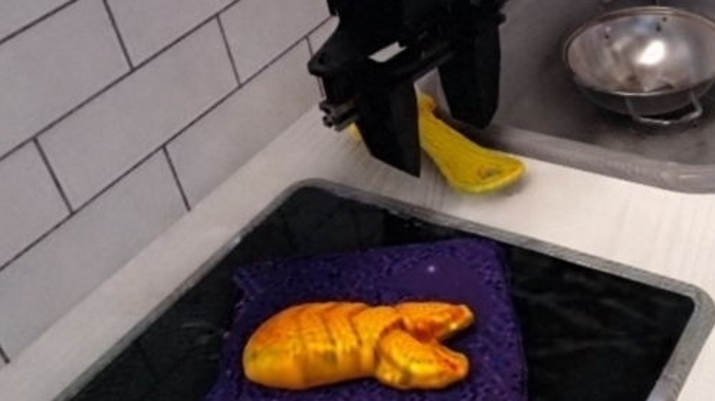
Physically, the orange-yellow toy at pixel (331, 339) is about 6.5 cm in length.
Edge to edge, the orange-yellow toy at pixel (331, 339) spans 2.4 cm.
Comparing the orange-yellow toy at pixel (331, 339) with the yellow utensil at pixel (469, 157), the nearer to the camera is the orange-yellow toy.
